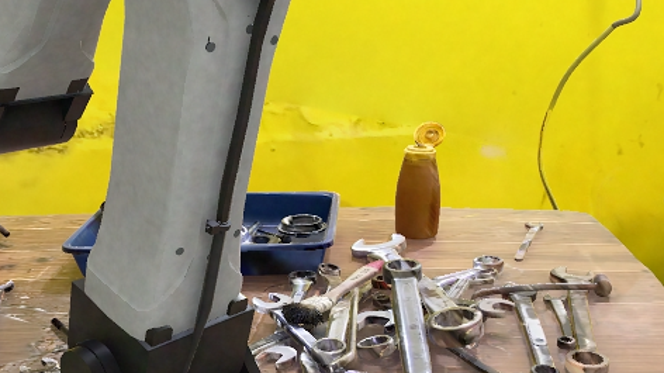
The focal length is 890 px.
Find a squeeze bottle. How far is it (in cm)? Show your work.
Pixel: (424, 168)
Edges: (415, 239), (423, 122)
Span in pixels = sqrt((423 - 415)^2 + (239 - 122)^2) = 117 px
Real span: about 14.7 cm
Depth = focal length * real span / span in pixels = 890 * 14.7 / 117 = 111.8 cm
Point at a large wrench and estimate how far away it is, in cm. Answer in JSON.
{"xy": [470, 328], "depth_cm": 73.0}
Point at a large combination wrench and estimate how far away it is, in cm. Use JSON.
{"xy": [408, 323], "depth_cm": 76.3}
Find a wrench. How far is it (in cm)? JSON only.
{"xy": [308, 339], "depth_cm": 74.6}
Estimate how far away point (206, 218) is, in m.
0.40
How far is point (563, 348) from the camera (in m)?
0.77
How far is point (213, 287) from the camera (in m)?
0.42
